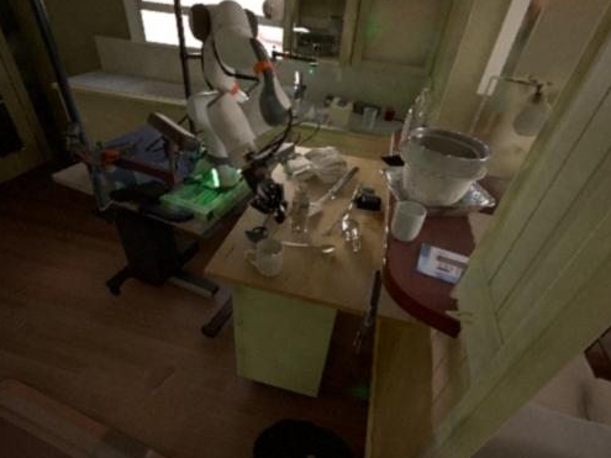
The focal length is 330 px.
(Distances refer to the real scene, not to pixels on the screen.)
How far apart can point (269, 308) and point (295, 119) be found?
4.774 ft

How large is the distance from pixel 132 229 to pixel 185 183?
58.5cm

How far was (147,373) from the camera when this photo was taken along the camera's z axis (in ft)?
5.486

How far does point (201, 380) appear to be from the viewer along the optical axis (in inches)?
65.66

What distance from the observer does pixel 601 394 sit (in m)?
1.287

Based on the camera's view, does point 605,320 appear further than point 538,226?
No

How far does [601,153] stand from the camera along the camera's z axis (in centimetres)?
41.8

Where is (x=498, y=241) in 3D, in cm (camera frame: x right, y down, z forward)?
(38.0, 2.5, 65.1)

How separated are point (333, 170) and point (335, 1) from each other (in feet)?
4.512

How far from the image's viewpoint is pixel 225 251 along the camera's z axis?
1.105 m

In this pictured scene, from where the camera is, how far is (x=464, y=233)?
103.3cm

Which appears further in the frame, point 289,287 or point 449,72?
point 449,72

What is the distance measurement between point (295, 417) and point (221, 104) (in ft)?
4.754

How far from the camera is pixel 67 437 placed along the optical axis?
1412 millimetres

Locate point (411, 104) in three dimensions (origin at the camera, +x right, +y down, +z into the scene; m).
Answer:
(0.787, -0.927, 2.444)

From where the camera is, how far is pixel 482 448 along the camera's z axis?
0.963 meters

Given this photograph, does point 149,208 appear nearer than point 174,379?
Yes
